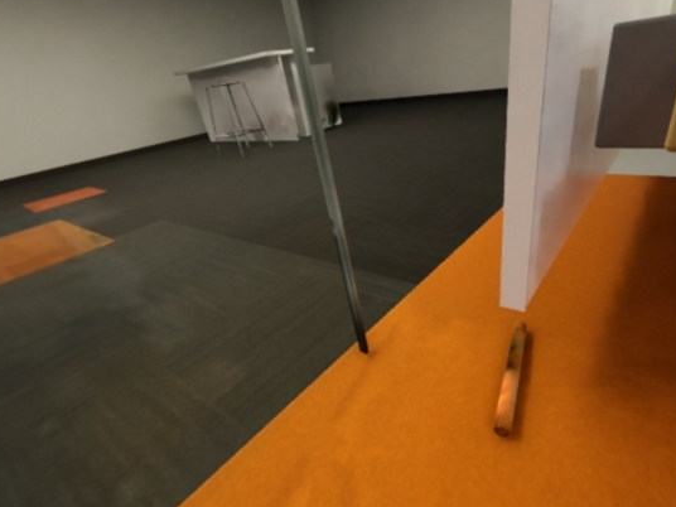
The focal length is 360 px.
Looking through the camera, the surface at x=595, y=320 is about 21.1 cm away.
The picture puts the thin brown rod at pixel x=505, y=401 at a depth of 16.6 cm.
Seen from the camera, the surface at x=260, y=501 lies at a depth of 16.1 cm.
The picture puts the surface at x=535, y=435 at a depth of 15.3 cm.
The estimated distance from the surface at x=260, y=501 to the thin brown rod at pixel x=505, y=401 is 12.5 cm.
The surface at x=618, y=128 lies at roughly 15.8 cm from the camera.
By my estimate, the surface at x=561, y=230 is 20.5 cm from the camera.
